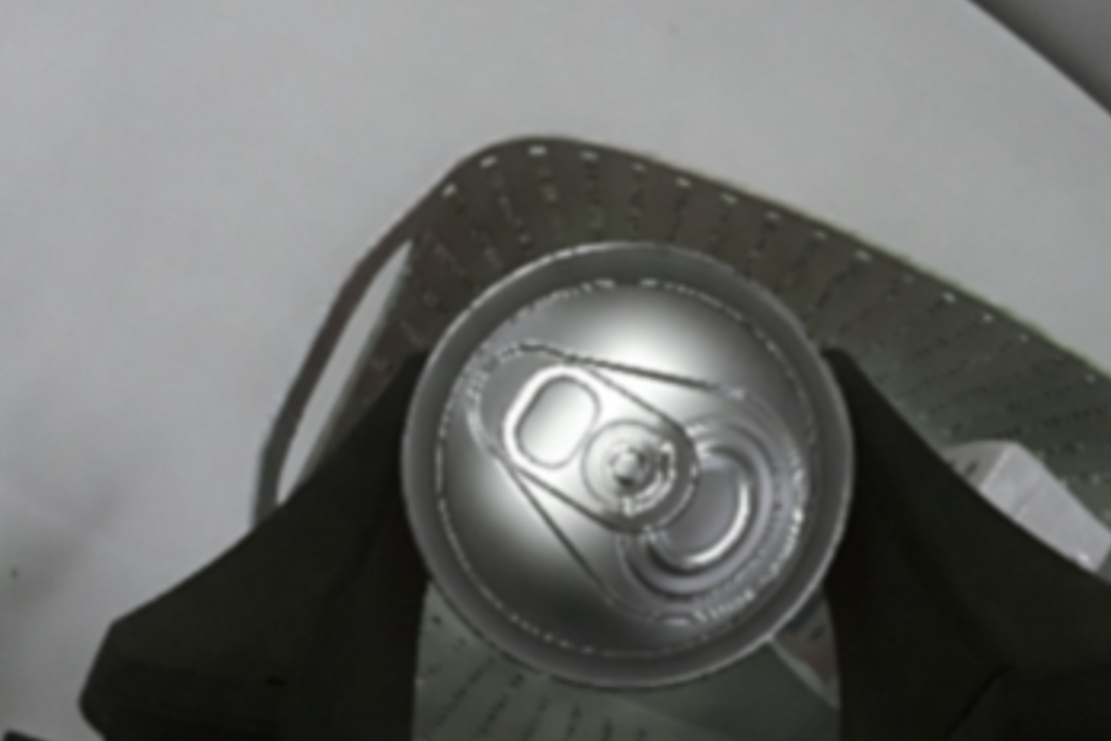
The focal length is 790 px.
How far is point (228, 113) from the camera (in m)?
0.283
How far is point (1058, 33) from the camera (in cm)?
27.7
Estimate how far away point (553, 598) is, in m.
0.088
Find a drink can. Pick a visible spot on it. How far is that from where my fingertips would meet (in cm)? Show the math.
Where the fingertips would meet: pixel (623, 399), depth ≈ 12.5 cm
Drink can: pixel (604, 547), depth ≈ 8.9 cm
Ahead = object depth − fingertip depth = 8.9 − 12.5 = -3.6 cm
Right of the fingertips ≈ -0.3 cm
Down from the fingertips ≈ 1.2 cm
Total distance = √(ahead² + right² + down²) = √((-3.6)² + (-0.3)² + 1.2²) = 3.8 cm
